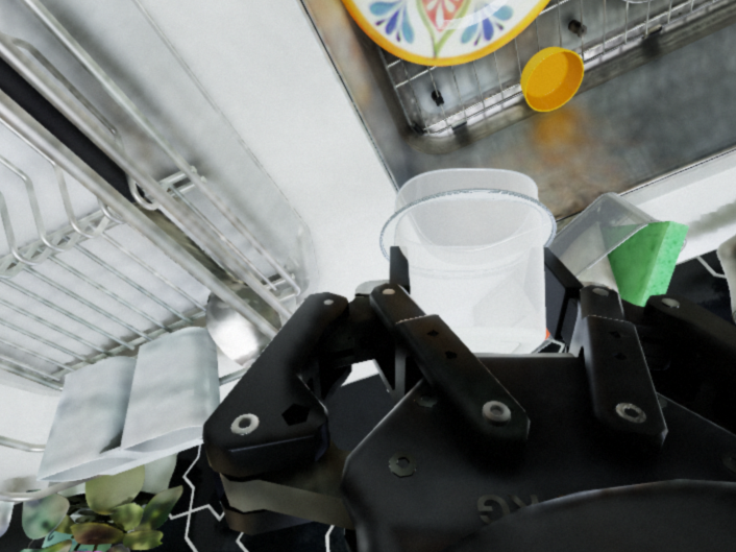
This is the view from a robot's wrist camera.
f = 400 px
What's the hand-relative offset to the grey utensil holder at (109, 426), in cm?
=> 26.9 centimeters to the left / 19.2 centimeters down / 8.5 centimeters forward
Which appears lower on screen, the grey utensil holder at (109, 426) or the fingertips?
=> the grey utensil holder at (109, 426)
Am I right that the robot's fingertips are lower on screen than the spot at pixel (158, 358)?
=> no
